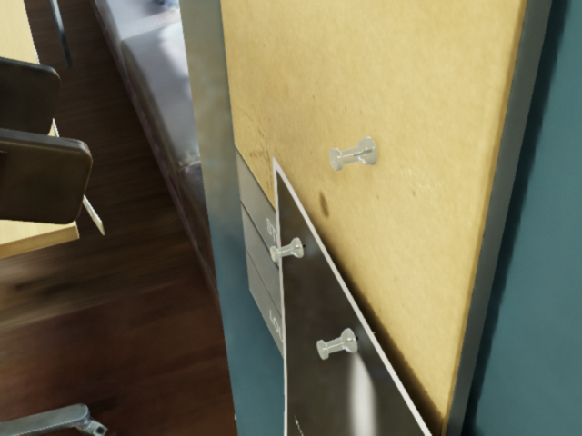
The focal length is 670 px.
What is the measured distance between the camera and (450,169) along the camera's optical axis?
0.555 ft

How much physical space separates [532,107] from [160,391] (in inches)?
71.47

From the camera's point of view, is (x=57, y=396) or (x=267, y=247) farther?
(x=57, y=396)

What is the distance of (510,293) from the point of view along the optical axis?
183 millimetres

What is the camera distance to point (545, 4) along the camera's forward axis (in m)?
0.13

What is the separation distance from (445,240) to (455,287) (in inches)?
0.52

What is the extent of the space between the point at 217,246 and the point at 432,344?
0.43 m

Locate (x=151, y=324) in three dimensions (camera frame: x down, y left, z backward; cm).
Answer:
(32.6, 42.5, -204.8)

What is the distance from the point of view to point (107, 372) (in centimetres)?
190.7

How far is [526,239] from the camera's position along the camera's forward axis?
0.17m

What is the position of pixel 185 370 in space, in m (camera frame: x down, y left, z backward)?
(0.432, 0.298, -1.906)

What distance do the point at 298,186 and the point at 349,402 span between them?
9.6 centimetres

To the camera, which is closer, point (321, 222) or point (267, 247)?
point (321, 222)

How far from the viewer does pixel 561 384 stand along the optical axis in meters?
0.17

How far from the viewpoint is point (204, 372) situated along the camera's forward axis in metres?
1.90

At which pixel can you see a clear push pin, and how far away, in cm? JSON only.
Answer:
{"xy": [367, 145], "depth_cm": 20.6}

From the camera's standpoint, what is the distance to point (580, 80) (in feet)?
0.45

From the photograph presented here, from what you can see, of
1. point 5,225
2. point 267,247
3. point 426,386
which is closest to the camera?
point 426,386
